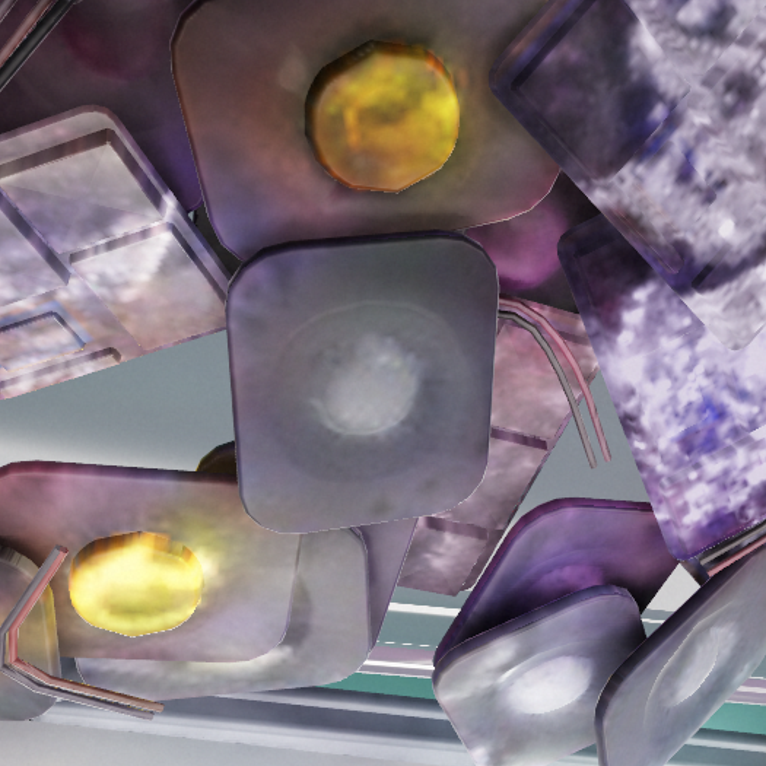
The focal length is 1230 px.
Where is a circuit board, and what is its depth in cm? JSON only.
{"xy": [718, 203], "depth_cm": 18.0}
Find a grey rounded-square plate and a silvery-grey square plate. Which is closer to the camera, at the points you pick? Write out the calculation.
Grey rounded-square plate: pixel (394, 383), depth ≈ 17.6 cm
Silvery-grey square plate: pixel (534, 664), depth ≈ 21.5 cm
Depths: 17.6 < 21.5
Closer to the camera: grey rounded-square plate
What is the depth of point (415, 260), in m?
0.17
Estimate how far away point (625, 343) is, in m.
0.19
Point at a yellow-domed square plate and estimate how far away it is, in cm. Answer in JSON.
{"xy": [359, 86], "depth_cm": 15.1}
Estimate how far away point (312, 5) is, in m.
0.15
